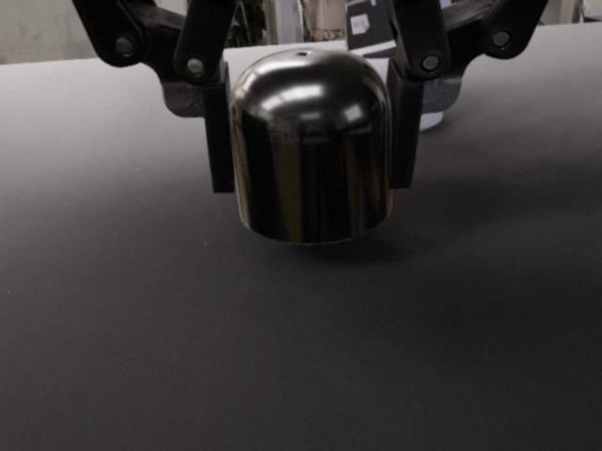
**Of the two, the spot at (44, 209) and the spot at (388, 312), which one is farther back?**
the spot at (44, 209)

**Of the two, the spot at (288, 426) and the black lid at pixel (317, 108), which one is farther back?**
the black lid at pixel (317, 108)

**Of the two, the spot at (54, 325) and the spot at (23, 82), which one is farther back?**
the spot at (23, 82)

